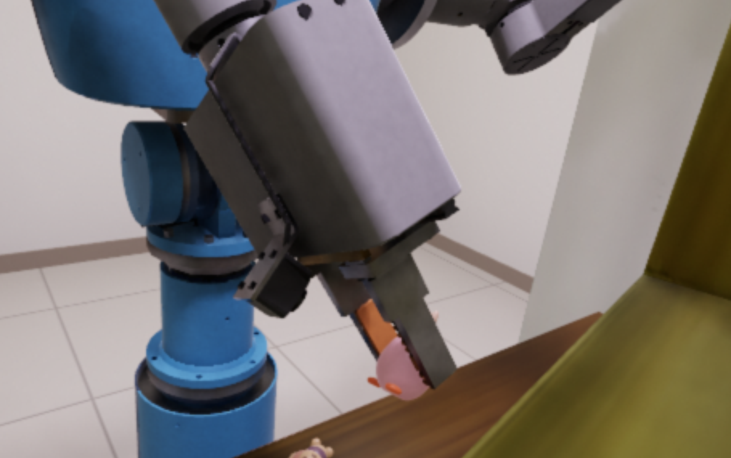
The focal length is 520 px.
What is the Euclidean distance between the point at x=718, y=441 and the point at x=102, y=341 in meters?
It's about 1.877 m.

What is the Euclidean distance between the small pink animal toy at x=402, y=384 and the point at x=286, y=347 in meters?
It's about 1.656 m.

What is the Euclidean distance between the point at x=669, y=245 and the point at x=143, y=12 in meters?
It's about 0.376 m.

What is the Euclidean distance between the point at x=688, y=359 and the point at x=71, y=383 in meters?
It's about 1.683 m.

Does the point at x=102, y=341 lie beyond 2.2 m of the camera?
no

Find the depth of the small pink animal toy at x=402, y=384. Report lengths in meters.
0.241 m, roughly.

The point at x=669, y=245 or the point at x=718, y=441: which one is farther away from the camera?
That's the point at x=669, y=245.

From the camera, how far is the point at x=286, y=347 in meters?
Roughly 1.831 m.

